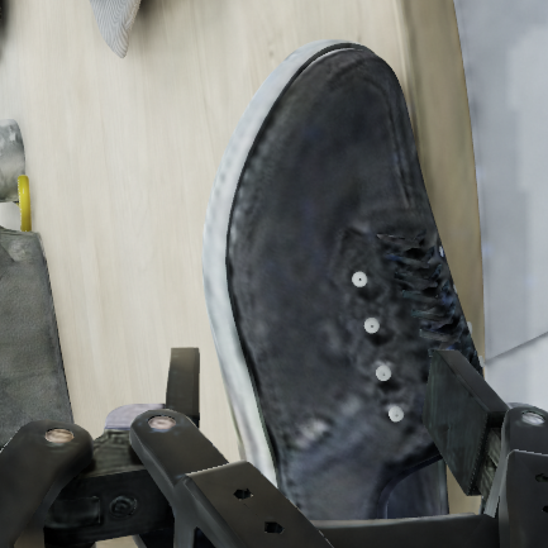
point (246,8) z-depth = 32 cm
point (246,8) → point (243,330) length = 19 cm
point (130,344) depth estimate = 51 cm
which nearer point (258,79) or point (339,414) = Point (339,414)
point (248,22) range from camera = 32 cm
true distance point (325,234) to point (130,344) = 34 cm
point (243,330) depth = 22 cm
